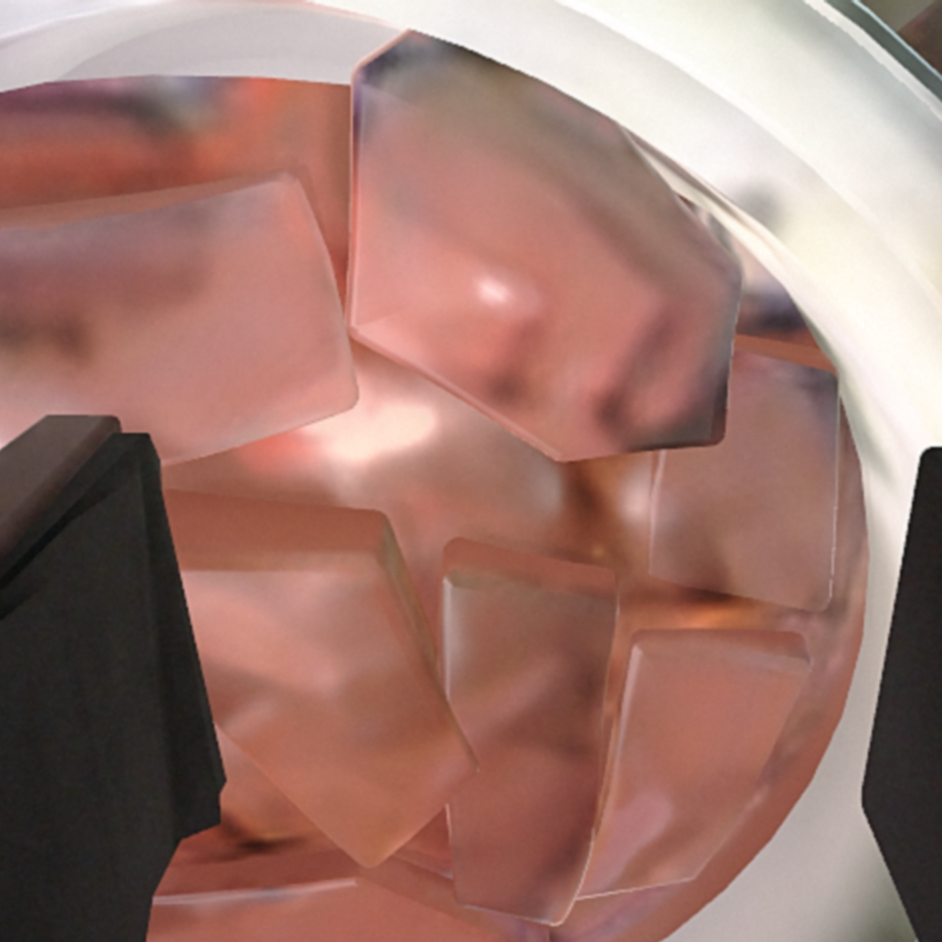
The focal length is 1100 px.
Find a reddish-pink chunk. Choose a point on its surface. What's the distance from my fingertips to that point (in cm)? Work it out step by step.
Where the fingertips would meet: at (537, 630), depth ≈ 6.7 cm
Reddish-pink chunk: at (530, 299), depth ≈ 10.2 cm
Forward = object depth - fingertip depth = 10.2 - 6.7 = 3.5 cm
Right of the fingertips ≈ 0.1 cm
Down from the fingertips ≈ -2.6 cm
Distance = √(forward² + right² + down²) = √(3.5² + 0.1² + (-2.6)²) = 4.4 cm
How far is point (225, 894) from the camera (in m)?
0.138
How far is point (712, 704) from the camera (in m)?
0.131
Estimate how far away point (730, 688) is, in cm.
13.0
